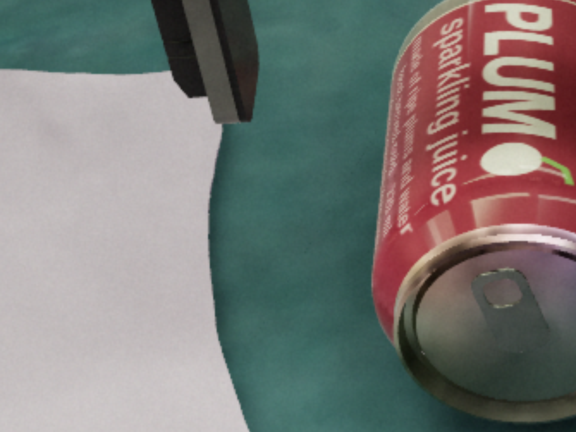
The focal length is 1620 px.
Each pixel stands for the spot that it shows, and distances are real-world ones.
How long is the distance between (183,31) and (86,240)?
11.4 cm

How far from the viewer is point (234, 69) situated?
305mm

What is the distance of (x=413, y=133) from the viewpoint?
1.117 feet

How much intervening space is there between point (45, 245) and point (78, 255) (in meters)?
0.01

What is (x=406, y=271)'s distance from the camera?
0.32 m

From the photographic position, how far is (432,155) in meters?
0.33

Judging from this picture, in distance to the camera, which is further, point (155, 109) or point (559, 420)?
point (155, 109)

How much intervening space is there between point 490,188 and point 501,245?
0.49 inches

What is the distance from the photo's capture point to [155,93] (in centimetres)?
45.2

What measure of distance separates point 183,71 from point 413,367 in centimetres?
7.6

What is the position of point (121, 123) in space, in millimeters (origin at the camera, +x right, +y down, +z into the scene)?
(-46, -25, 442)

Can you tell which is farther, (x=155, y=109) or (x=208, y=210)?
(x=155, y=109)

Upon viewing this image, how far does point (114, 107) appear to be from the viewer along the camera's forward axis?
448 mm

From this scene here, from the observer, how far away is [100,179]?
1.398ft

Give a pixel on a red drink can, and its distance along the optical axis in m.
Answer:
(566,320), 0.319 m

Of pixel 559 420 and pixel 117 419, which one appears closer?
pixel 559 420

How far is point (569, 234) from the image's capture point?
1.012ft

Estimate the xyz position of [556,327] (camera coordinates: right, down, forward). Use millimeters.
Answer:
(53, 22, 320)
